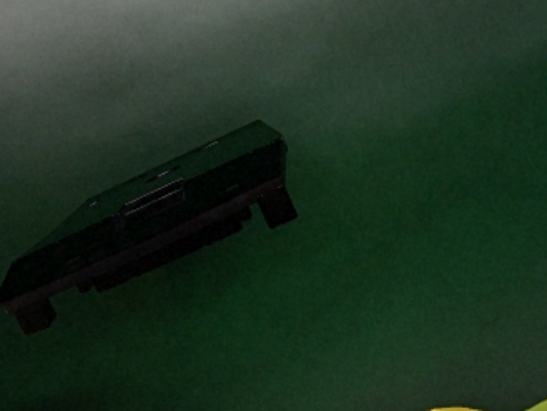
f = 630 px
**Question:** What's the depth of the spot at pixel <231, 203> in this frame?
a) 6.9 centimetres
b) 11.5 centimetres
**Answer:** a

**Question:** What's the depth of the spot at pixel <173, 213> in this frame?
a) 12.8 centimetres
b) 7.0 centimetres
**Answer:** b

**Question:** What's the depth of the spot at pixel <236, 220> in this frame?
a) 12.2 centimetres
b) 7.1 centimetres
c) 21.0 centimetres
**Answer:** b

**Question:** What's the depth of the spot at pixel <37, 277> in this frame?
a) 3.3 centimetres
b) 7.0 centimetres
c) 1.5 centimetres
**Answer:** b

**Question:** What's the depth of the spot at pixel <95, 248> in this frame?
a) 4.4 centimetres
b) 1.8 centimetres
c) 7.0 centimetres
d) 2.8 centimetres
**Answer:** c

